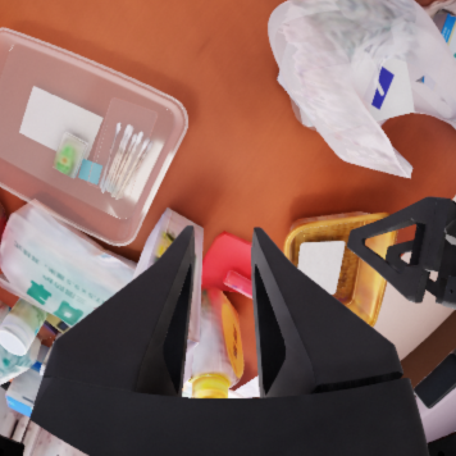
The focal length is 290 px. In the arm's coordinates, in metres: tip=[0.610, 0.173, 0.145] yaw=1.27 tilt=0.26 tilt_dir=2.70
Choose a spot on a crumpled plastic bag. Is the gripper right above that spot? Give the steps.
Crumpled plastic bag: pixel (327, 71)
Going straight down, the gripper lands at: (215, 147)
Gap right in the picture ≈ 0.079 m
Gap up in the picture ≈ 0.079 m
Picture right, in the arm's axes = (cos(yaw), sin(yaw)) = (cos(1.27), sin(1.27)) = (0.296, 0.955)
Picture up, in the arm's axes = (-sin(yaw), cos(yaw)) = (-0.955, 0.296)
Move = gap right * picture right + gap up * picture up = 0.079 * (0.296, 0.955) + 0.079 * (-0.955, 0.296) = (-0.052, 0.099) m
Goal = tip + move = (0.610, 0.173) + (-0.052, 0.099) = (0.558, 0.272) m
Length of the move = sqrt((-0.052)^2 + 0.099^2) = 0.112 m
Lined up (within 0.02 m)? 0.112 >= 0.02, so no
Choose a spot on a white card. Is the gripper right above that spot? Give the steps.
White card: pixel (58, 114)
Going straight down, the gripper lands at: (215, 147)
Gap right in the picture ≈ -0.172 m
Gap up in the picture ≈ 0.042 m
Picture right, in the arm's axes = (cos(yaw), sin(yaw)) = (cos(1.27), sin(1.27)) = (0.296, 0.955)
Picture up, in the arm's axes = (-sin(yaw), cos(yaw)) = (-0.955, 0.296)
Move = gap right * picture right + gap up * picture up = -0.172 * (0.296, 0.955) + 0.042 * (-0.955, 0.296) = (-0.091, -0.152) m
Goal = tip + move = (0.610, 0.173) + (-0.091, -0.152) = (0.519, 0.021) m
Length of the move = sqrt((-0.091)^2 + (-0.152)^2) = 0.177 m
Lined up (within 0.02 m)? 0.177 >= 0.02, so no
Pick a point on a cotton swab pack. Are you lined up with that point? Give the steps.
Cotton swab pack: pixel (130, 130)
Going straight down, the gripper lands at: (215, 147)
Gap right in the picture ≈ -0.087 m
Gap up in the picture ≈ 0.021 m
Picture right, in the arm's axes = (cos(yaw), sin(yaw)) = (cos(1.27), sin(1.27)) = (0.296, 0.955)
Picture up, in the arm's axes = (-sin(yaw), cos(yaw)) = (-0.955, 0.296)
Move = gap right * picture right + gap up * picture up = -0.087 * (0.296, 0.955) + 0.021 * (-0.955, 0.296) = (-0.046, -0.077) m
Goal = tip + move = (0.610, 0.173) + (-0.046, -0.077) = (0.564, 0.096) m
Length of the move = sqrt((-0.046)^2 + (-0.077)^2) = 0.090 m
Lined up (within 0.02 m)? 0.090 >= 0.02, so no
